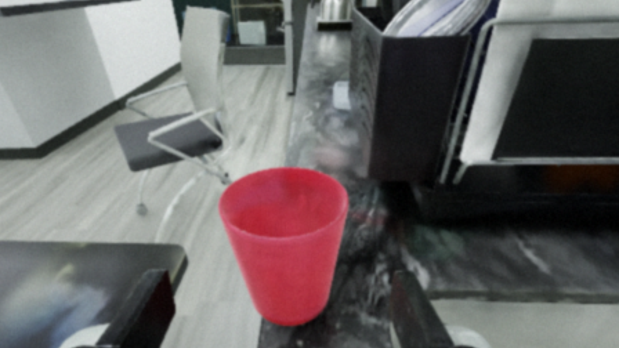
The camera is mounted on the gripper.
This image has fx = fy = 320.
1. How wide is the red cup at pixel (270,246), for grasping purposes? (Unit: centimeters) Don't use digits.
Seven centimetres.
2. The red cup at pixel (270,246) — how long is it? (Unit: centimeters) Don't use digits.
Ten centimetres.
3. I'd like the distance from the camera to the steel coffee carafe at pixel (339,7). (Unit: centimeters) Don't use digits.
One hundred thirty-nine centimetres.
